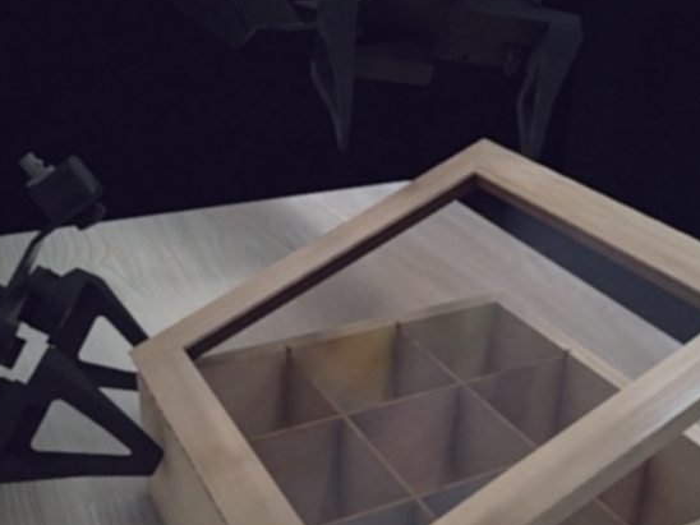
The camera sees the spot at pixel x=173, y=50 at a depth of 1.73m.
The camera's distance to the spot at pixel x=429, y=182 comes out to 0.52m.
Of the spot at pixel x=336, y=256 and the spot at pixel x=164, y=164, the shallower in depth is the spot at pixel x=336, y=256.
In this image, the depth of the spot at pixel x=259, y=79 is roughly 1.76m.
